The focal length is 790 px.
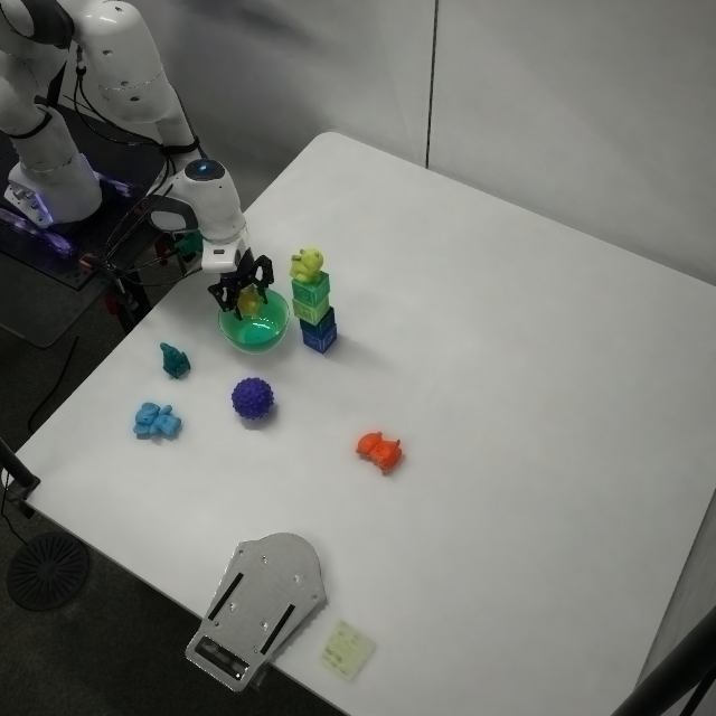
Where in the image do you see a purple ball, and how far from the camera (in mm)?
[255, 405], 1559 mm

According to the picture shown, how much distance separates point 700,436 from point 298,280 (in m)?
0.861

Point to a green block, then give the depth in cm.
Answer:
(313, 292), 153.1 cm

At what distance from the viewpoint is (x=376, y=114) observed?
1.987 metres

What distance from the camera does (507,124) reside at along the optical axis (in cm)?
178.4

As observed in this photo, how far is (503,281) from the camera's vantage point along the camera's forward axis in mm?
1812

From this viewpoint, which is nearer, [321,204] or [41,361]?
[321,204]

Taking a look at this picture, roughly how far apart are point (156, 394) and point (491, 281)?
2.590ft

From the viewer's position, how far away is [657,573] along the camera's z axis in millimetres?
1424

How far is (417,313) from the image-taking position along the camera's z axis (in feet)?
5.788

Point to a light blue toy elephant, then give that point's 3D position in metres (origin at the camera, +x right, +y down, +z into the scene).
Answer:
(160,422), at (-0.397, 0.129, 1.584)

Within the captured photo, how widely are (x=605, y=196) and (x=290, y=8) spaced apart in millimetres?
867

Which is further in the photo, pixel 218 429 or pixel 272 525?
pixel 218 429

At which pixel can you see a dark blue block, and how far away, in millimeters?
(326,327), 1656 millimeters

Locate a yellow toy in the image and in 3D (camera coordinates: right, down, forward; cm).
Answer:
(308, 271), at (-9.6, -16.7, 151.5)

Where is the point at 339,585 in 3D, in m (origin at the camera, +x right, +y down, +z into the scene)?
(-0.033, 0.410, 1.422)

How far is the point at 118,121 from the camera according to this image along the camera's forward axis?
2.680 m

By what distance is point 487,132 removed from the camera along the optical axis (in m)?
1.833

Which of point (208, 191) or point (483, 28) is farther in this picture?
point (483, 28)

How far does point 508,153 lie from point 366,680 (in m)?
1.193

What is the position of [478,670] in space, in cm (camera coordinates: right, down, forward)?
(20.4, 53.0, 133.6)

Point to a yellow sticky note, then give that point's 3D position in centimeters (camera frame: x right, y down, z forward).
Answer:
[345,656], at (-2.2, 51.1, 135.0)

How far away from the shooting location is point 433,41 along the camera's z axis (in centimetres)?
172.8
